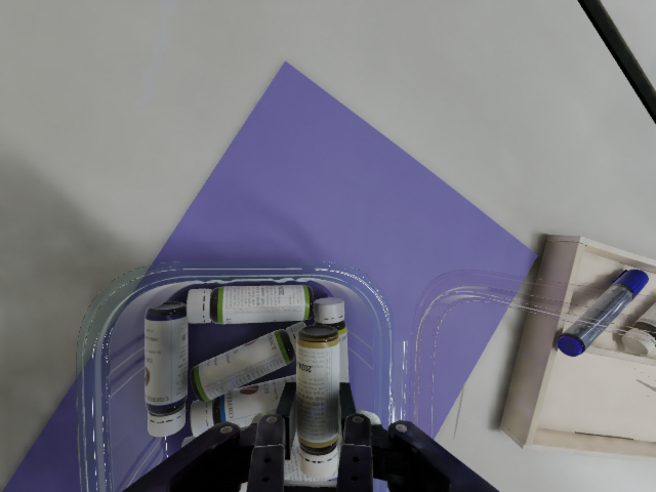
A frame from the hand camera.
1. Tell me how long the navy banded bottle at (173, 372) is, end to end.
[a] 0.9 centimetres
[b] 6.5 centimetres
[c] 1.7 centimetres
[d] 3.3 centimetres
b
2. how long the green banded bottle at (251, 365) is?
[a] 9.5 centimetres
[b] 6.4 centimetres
b
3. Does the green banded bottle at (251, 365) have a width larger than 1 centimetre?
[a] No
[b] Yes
b
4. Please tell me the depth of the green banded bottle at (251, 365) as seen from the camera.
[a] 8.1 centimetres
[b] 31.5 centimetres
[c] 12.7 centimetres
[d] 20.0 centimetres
d
